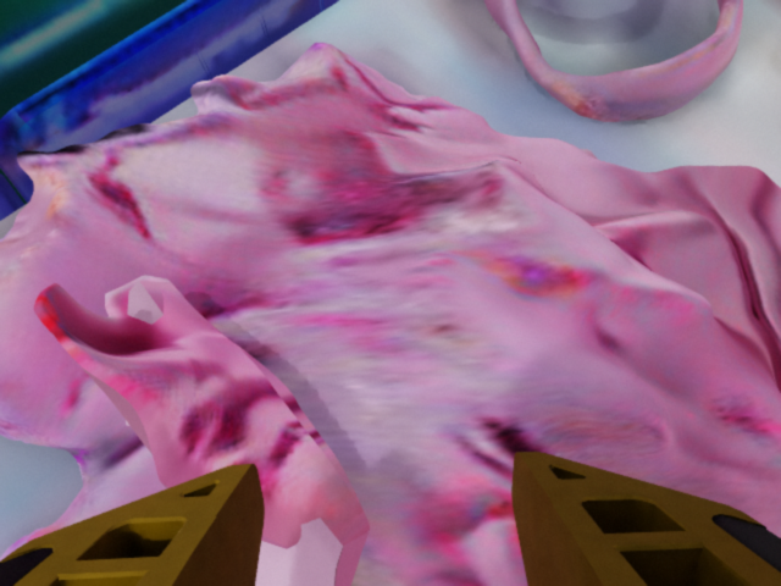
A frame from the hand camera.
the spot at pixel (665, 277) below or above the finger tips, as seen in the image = above
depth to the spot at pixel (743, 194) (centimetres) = 19.6
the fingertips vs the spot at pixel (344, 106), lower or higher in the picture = lower
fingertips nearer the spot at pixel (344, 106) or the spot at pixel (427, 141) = spot at pixel (427, 141)
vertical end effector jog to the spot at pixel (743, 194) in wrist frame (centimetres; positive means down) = -2.8
